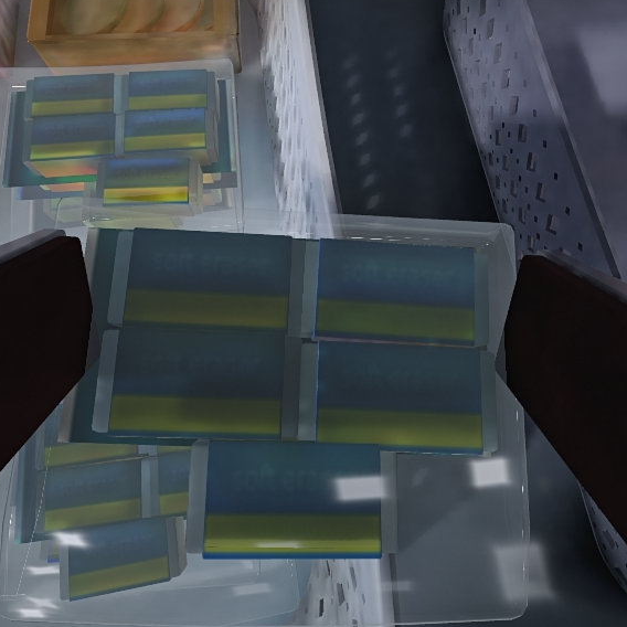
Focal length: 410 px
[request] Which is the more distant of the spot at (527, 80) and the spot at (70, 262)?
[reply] the spot at (527, 80)
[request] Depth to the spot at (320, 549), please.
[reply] 7.1 cm
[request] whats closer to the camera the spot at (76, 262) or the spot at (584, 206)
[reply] the spot at (76, 262)
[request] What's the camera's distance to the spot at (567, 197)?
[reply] 12.5 cm
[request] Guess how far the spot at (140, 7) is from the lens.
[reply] 18.5 cm
